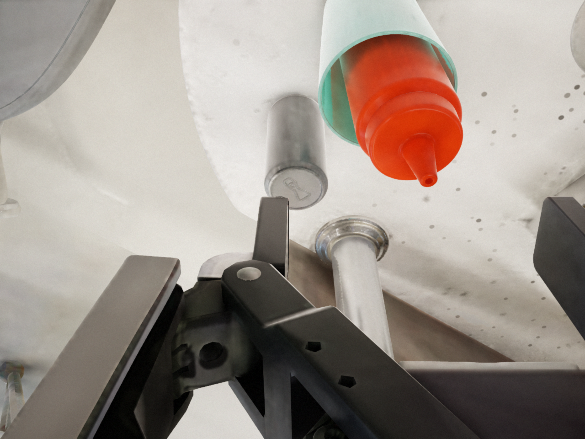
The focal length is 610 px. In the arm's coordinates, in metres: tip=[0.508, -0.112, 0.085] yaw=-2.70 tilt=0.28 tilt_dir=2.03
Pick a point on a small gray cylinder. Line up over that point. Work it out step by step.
Small gray cylinder: pixel (301, 142)
Going straight down, the gripper lands at: (395, 145)
Offset right in the picture ≈ -0.028 m
Offset up in the picture ≈ -0.039 m
Picture right, in the arm's axes = (cos(yaw), sin(yaw)) = (cos(-2.70), sin(-2.70)) = (-0.904, -0.427)
Picture up, in the arm's axes = (-sin(yaw), cos(yaw)) = (0.427, -0.904)
Move = offset right × picture right + offset up × picture up = -0.028 × (-0.904, -0.427) + (-0.039) × (0.427, -0.904) = (0.009, 0.047) m
New position = tip + move = (0.508, -0.112) + (0.009, 0.047) = (0.517, -0.065) m
Distance to move = √(0.009² + 0.047²) = 0.048 m
Lined up before moving (within 0.02 m)? 0.048 ≥ 0.02, so no
